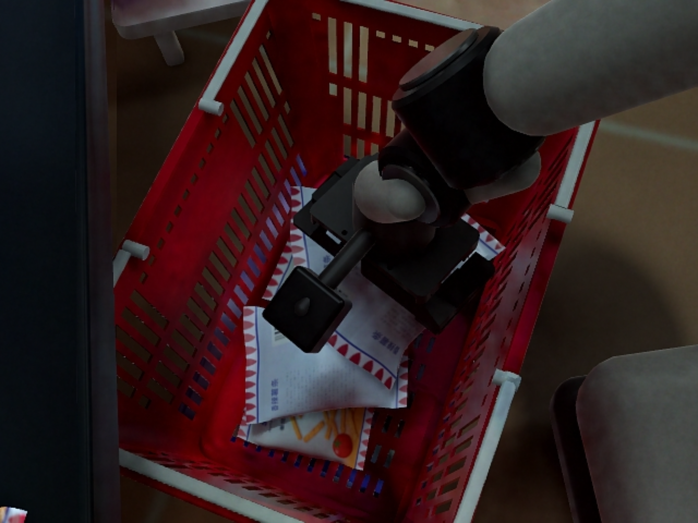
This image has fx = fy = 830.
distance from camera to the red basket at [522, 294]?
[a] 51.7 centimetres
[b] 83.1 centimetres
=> [a]
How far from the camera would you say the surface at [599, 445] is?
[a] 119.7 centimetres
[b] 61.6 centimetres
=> [b]
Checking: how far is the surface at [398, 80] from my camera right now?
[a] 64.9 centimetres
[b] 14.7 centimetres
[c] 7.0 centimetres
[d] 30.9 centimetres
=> [a]
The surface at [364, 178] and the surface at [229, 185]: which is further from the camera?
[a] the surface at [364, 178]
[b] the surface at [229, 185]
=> [b]
